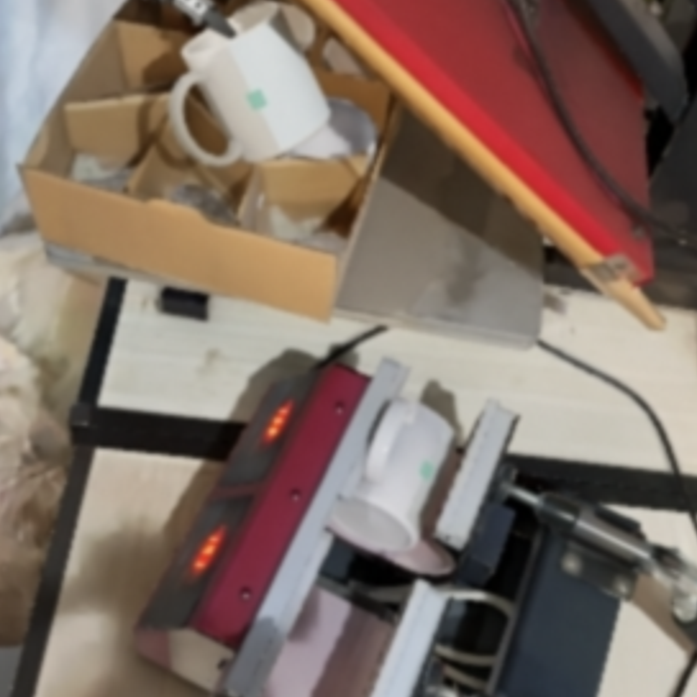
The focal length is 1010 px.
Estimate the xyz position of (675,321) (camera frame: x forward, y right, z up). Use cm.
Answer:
(110.2, 35.2, 3.3)

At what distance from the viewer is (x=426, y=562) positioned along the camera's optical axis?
86.8 cm

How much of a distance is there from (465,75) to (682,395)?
0.520 meters

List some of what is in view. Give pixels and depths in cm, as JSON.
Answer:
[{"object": "mug heat press", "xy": [265, 539], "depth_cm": 77.0}, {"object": "white mug", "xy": [237, 78], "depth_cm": 72.8}]

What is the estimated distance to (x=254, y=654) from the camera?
72.8 centimetres

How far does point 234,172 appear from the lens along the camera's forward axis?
89.5 centimetres

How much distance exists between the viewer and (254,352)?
102.5 cm

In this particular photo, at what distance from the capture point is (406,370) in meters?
0.858

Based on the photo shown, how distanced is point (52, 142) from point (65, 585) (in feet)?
1.233

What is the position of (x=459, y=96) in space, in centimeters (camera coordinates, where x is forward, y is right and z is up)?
(66.3, 7.5, 17.0)

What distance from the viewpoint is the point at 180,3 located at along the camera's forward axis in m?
0.754

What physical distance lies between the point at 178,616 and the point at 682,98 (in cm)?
59.1

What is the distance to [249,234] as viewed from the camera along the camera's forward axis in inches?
31.97

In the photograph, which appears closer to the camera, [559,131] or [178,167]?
[559,131]

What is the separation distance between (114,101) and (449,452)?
0.421 m

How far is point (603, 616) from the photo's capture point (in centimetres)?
80.9
